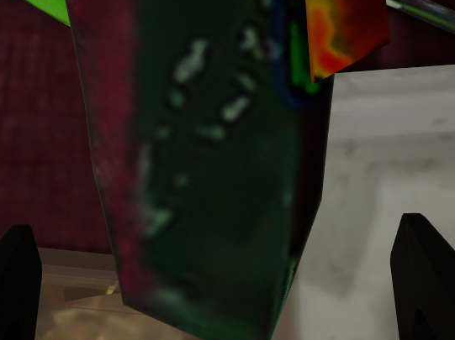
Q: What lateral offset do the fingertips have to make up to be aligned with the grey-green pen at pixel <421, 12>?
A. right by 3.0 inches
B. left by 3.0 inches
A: A. right by 3.0 inches
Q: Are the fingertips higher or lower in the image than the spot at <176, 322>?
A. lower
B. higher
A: B. higher
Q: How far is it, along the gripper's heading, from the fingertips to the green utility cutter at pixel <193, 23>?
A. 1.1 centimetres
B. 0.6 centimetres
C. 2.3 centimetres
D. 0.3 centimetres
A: C. 2.3 centimetres
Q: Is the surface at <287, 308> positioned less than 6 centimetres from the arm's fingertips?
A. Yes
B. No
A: B. No
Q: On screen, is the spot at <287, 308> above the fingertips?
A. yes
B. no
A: B. no
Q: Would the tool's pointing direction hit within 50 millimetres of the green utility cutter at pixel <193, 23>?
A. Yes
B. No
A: A. Yes
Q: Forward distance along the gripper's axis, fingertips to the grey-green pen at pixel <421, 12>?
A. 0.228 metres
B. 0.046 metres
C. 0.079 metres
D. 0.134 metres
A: D. 0.134 metres
